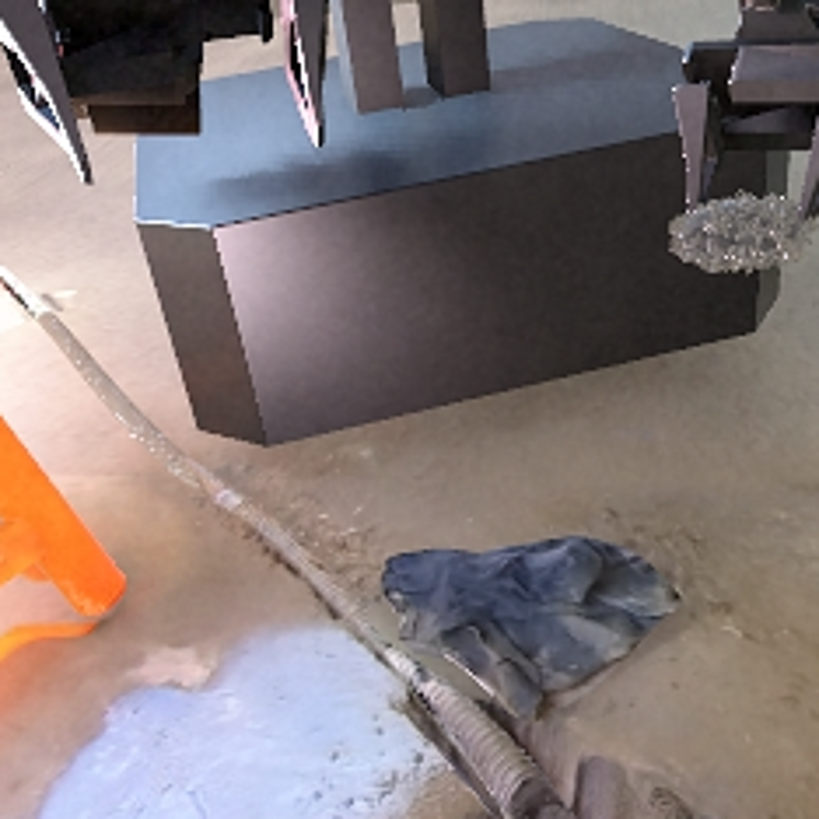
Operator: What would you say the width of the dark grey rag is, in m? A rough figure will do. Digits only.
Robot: 0.18
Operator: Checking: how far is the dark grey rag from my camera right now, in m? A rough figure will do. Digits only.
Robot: 0.70
